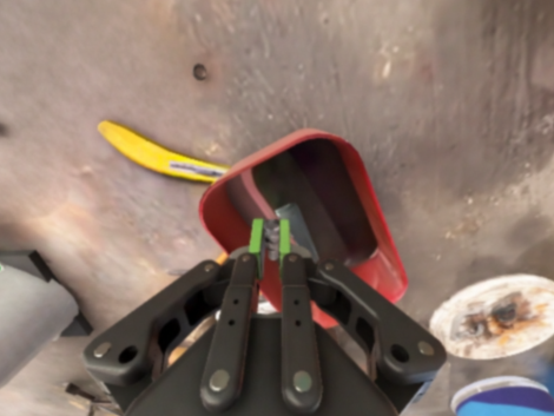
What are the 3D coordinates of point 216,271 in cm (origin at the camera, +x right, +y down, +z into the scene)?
(-3.1, 3.2, 11.2)

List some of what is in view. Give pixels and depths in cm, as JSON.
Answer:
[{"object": "yellow utility knife", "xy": [171, 159], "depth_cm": 21.8}, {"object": "white stained round plate", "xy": [500, 328], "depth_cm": 32.7}]

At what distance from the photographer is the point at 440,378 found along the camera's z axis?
1.021 feet

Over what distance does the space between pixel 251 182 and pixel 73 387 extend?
607mm

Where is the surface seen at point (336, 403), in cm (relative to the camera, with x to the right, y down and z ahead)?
(1.8, 5.9, 6.7)

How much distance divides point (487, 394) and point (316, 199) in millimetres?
551

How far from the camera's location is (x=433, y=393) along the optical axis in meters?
0.331

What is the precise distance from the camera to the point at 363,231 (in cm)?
23.1

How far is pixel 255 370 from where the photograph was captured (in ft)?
0.247

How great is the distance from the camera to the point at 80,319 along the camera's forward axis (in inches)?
13.81

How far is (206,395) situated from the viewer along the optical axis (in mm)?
65

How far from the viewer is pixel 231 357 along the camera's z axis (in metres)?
0.073

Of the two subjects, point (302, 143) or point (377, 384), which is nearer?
point (377, 384)

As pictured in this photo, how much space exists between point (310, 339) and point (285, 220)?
86 millimetres

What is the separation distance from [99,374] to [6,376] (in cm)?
35.6

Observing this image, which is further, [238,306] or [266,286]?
[266,286]

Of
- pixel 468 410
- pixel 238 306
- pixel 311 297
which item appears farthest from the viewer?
pixel 468 410

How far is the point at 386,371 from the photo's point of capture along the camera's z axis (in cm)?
7.7
